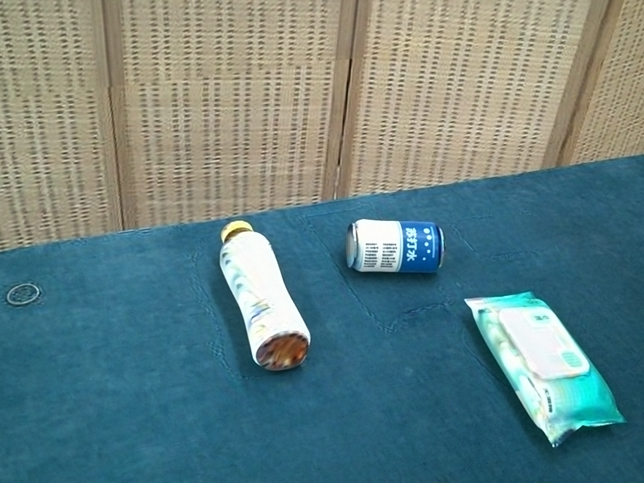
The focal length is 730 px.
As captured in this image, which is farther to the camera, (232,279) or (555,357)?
(232,279)

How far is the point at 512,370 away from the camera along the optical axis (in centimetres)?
80.5

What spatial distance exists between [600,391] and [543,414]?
74 mm

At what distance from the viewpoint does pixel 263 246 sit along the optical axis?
883 millimetres

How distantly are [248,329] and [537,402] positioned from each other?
0.32m

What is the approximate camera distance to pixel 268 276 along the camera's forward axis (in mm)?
840

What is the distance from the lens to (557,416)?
0.76 metres

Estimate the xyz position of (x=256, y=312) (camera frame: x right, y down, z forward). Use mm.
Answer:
(-72, 79, 801)

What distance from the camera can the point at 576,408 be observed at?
2.512 feet

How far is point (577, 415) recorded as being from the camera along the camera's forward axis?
0.77m

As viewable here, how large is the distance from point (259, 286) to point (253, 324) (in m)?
0.05

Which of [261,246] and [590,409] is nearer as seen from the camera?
[590,409]

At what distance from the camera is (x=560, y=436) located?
0.74m

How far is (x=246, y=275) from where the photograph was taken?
2.768 feet

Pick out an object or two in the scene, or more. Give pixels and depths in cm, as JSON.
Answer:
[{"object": "white bottle", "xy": [255, 289], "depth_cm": 82.5}]

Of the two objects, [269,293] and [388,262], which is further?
[388,262]

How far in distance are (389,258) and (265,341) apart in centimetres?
22.8

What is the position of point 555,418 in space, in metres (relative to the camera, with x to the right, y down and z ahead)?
(0.244, 0.185, 0.759)
